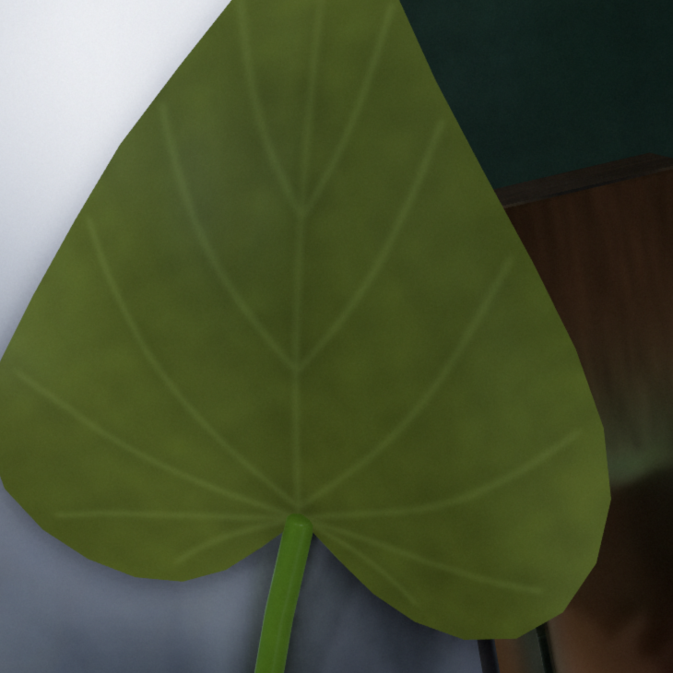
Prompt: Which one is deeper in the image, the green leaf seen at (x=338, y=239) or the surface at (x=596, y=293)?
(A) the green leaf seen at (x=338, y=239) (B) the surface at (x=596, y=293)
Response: B

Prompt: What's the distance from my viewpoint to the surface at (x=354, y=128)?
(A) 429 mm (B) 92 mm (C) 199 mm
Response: B

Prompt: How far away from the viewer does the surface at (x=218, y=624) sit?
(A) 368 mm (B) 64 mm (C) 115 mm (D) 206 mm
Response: C

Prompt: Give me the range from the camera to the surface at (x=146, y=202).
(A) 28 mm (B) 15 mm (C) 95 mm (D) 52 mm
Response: C

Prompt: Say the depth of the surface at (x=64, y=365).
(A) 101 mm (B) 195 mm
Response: A

